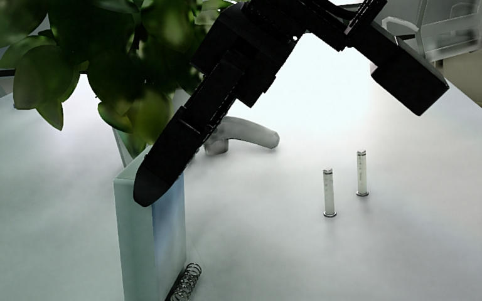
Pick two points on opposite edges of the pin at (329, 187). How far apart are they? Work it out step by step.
True size ≈ 5.9 cm
Endpoints: (329, 167), (329, 217)
Size in the image = 217 − 167 = 50 px
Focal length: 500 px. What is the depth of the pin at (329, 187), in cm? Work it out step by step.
Depth = focal length × true size ÷ size in the image = 500 × 5.9 ÷ 50 = 59.0 cm
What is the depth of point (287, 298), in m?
0.445
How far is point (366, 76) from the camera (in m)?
1.210
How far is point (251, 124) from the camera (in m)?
0.798
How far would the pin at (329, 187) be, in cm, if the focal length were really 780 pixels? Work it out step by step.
Depth = focal length × true size ÷ size in the image = 780 × 5.9 ÷ 50 = 92.0 cm
